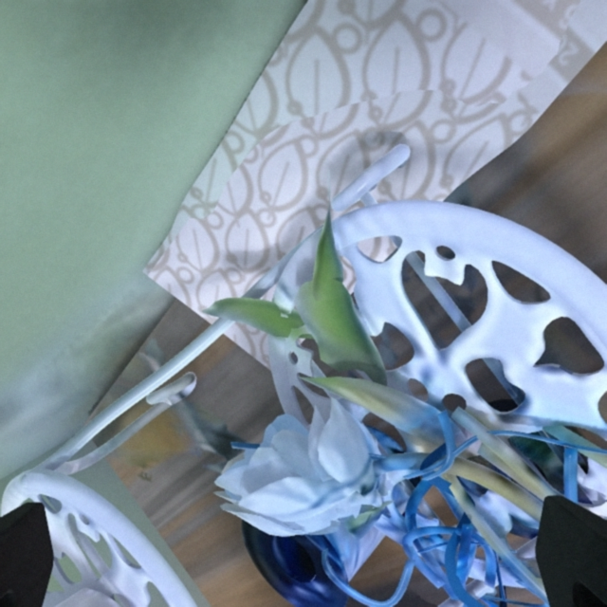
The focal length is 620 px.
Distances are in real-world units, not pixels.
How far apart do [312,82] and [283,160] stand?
50 millimetres

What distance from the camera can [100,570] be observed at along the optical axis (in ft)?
1.28

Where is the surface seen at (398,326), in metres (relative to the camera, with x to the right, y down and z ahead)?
(0.048, 0.012, 0.313)

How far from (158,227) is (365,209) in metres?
0.16

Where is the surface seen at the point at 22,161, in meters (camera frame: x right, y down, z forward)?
(-0.111, -0.056, 0.246)

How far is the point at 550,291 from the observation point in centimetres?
25.8

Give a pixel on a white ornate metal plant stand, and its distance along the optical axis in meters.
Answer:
(442,374), 0.308 meters

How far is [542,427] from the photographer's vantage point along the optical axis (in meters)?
0.29

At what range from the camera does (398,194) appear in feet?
1.11

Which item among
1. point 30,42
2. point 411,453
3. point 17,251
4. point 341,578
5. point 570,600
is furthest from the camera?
point 341,578

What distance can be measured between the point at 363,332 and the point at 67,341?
0.26 meters

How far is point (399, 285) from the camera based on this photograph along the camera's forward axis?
0.991ft

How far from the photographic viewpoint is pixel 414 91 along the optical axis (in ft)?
0.98

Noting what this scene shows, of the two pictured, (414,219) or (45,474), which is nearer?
(414,219)

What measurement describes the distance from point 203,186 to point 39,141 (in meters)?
0.14

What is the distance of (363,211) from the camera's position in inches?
11.75

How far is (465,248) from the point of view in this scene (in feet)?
0.90

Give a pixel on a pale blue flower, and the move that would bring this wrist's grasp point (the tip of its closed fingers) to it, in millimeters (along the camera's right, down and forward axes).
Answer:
[291,493], offset (-5, 54, 197)

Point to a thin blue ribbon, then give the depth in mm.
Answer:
(454, 586), 344 mm

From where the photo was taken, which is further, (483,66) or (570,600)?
(483,66)
